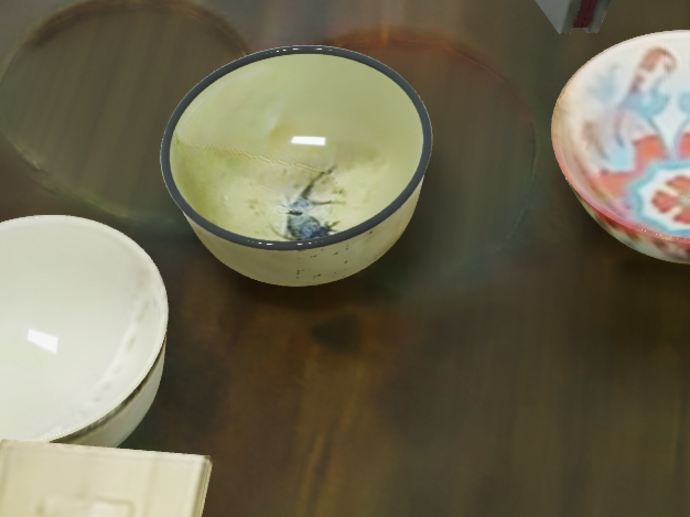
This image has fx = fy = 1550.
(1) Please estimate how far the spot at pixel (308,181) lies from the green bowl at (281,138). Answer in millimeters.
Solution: Taking depth into account, the spot at pixel (308,181) and the green bowl at (281,138) are 24mm apart.
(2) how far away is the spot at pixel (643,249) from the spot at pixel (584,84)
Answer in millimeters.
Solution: The straight-line distance between the spot at pixel (584,84) and the spot at pixel (643,249) is 84mm.
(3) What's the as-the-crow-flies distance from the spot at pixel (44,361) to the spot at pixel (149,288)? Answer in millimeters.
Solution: The direct distance between the spot at pixel (44,361) and the spot at pixel (149,288) works out to 62mm.
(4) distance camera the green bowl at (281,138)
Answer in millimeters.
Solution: From the lens, the green bowl at (281,138) is about 702mm away.
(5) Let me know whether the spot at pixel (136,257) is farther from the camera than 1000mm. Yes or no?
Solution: no
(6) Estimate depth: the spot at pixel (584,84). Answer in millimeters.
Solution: The distance from the camera to the spot at pixel (584,84) is 673mm.
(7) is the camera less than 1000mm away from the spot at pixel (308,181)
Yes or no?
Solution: yes
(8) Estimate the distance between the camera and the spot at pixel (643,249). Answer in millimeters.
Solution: From the look of it, the spot at pixel (643,249) is 634mm from the camera.
